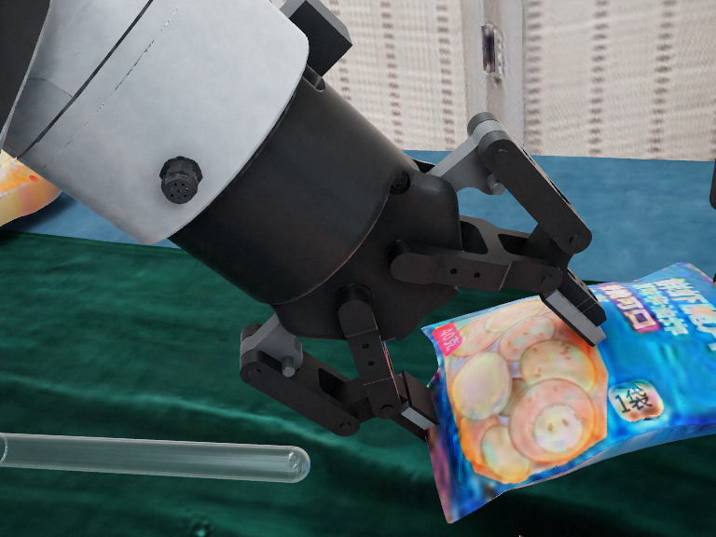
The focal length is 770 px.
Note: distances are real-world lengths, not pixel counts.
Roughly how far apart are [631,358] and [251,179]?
17.8cm

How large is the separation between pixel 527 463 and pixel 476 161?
0.120m

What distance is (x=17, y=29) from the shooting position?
162 millimetres

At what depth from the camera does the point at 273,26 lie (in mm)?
228

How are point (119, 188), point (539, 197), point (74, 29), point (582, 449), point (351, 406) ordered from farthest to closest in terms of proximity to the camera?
1. point (351, 406)
2. point (582, 449)
3. point (539, 197)
4. point (119, 188)
5. point (74, 29)

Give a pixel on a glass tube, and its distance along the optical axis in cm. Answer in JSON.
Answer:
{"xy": [262, 468], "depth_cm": 42.3}

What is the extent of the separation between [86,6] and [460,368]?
0.216 meters

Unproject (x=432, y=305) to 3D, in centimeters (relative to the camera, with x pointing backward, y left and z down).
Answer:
(-29.4, -2.8, 1.4)

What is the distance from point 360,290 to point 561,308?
0.081 meters

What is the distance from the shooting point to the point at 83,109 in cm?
20.3

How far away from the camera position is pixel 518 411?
306 mm

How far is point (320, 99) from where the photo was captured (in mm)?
242

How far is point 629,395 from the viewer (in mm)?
309

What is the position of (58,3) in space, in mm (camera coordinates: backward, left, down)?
(-188, 73, -64)

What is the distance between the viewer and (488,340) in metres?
0.340

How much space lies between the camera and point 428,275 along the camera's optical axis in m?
0.275

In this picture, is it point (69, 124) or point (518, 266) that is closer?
point (69, 124)

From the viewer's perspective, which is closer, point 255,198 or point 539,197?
point 255,198
